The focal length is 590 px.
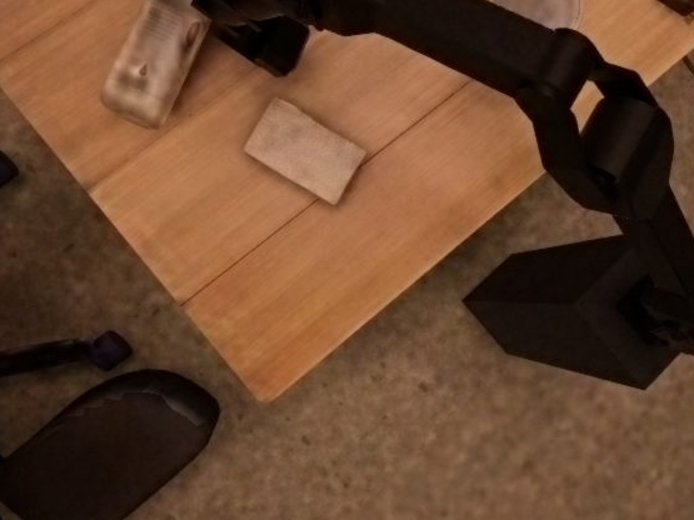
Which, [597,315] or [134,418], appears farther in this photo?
[134,418]

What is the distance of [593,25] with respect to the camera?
704 millimetres

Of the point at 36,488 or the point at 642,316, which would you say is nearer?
the point at 642,316

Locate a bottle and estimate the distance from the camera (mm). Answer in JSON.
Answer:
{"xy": [156, 66], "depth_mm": 588}

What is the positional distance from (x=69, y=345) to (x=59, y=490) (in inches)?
8.64

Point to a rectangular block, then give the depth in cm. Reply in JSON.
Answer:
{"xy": [301, 150], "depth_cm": 63.8}

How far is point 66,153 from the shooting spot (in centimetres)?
63.1

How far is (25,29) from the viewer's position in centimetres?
63.4

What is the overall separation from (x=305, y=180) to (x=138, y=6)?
10.13 inches

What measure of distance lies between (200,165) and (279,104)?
0.11 meters

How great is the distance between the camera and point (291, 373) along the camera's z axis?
2.106ft

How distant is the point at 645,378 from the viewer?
0.69m

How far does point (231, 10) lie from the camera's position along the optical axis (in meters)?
0.51

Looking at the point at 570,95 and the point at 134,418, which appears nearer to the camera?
the point at 570,95

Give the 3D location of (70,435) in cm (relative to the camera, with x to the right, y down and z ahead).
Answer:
(-38.4, 24.5, 85.8)

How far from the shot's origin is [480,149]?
2.229 ft

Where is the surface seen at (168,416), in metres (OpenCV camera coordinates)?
(-0.256, 0.226, 0.872)

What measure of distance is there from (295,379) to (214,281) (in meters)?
0.14

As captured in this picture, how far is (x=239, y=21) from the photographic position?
20.78 inches
